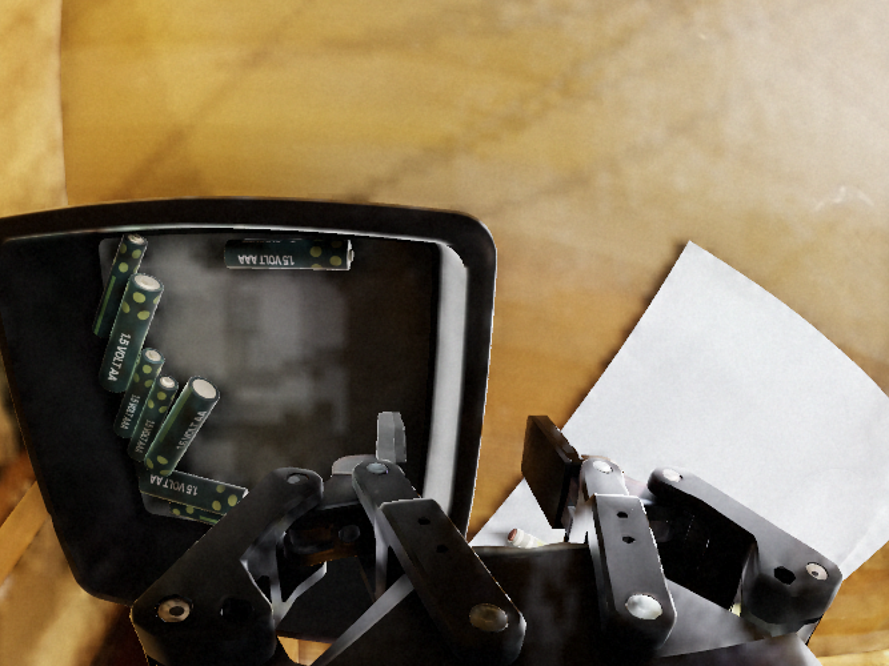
Along the gripper's pointing direction, would the large battery seen at <209, 501> lie beyond a 60 mm advance? (yes/no) -> No
How should I move, left or right, to get my gripper in line with the battery seen at <116, 380>? -> Left
How far is it from the fingertips to the small battery seen at <145, 433> (millimetres)? -> 131 mm
With 40 mm more along my pointing direction, would I still be short of the battery seen at <116, 380>? (yes/no) -> No
left/right distance from the fingertips to the large battery seen at <209, 501>
Report lengths in millimetres. -> Left by 100 mm
In the wrist view, how should the gripper be shifted to sit in line with the surface at <300, 369> (millimetres)? -> Left by 57 mm, up by 15 mm
